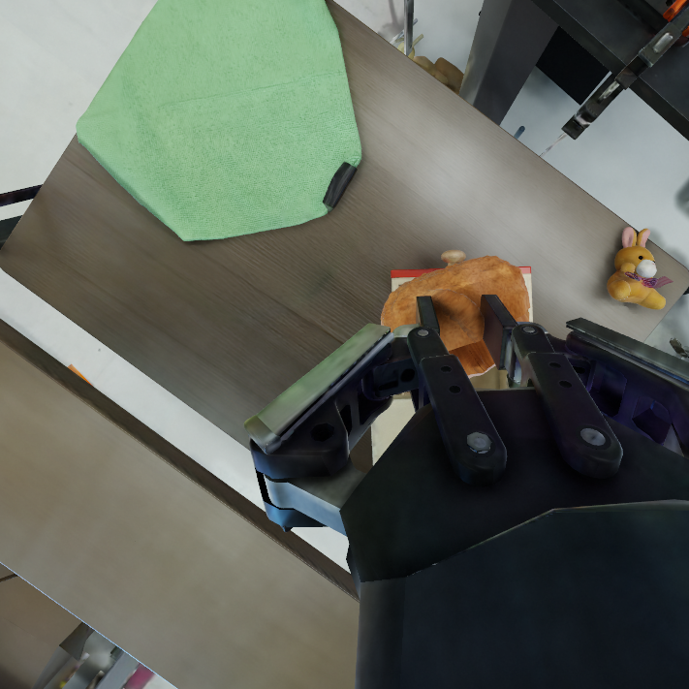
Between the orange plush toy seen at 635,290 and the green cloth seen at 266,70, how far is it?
43.7 cm
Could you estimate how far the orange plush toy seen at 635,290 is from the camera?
27.1 cm
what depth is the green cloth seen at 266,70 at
32.6 cm
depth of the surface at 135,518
30.3 cm
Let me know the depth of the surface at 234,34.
32.5 cm
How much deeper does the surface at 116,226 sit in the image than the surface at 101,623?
6.9 cm
